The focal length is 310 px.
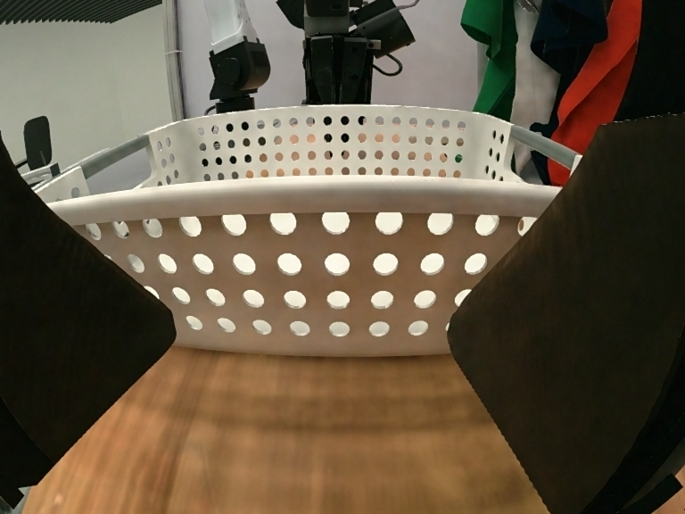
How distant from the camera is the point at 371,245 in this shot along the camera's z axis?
0.298 ft

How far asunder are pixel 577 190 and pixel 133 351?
4.06 inches

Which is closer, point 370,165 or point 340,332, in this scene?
point 340,332

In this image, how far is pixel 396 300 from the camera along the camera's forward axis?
0.10m

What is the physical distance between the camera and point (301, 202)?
0.08m

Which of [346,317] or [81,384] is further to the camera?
[346,317]

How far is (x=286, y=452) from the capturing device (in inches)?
3.59

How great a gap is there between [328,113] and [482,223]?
157 millimetres

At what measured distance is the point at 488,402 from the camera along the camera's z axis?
6.1 centimetres

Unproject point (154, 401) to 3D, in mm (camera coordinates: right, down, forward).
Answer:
(-79, 60, 104)

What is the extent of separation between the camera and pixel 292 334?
117 millimetres

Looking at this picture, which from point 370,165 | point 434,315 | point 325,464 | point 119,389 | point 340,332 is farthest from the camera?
point 370,165

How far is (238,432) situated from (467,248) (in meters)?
0.10

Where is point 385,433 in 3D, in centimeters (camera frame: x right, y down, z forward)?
(1.5, 6.3, 9.8)

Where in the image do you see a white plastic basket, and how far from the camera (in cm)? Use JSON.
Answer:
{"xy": [337, 261], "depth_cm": 18.5}

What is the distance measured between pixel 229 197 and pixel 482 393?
7.9cm

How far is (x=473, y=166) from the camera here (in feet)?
0.86

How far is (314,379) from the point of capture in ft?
0.39
